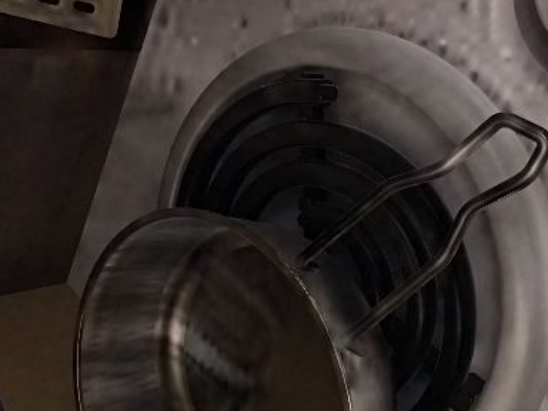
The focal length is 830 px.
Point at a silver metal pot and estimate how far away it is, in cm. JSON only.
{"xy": [173, 350], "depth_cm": 25.2}
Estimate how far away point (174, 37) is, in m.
0.276
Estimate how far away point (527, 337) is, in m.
0.192
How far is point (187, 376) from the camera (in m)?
0.250
